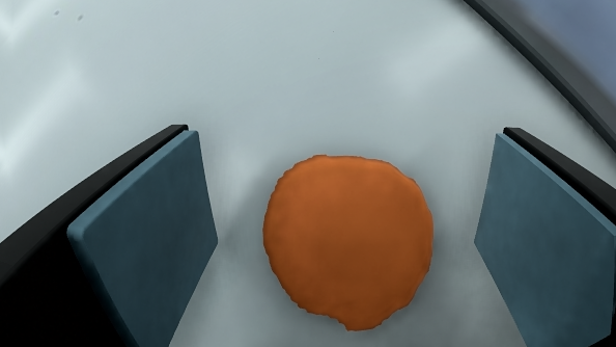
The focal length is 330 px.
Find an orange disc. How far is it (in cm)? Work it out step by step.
Position in the image: (333, 244)
Edge pixels: (268, 200), (426, 273)
Apparent size = √((426 - 268)² + (273 - 200)²) = 174 px
True size ≈ 4.5 cm
Distance = focal length · true size / apparent size = 330 · 4.5 / 174 = 8.5 cm
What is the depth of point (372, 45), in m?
0.100
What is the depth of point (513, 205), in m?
0.057
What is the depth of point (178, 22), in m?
0.102
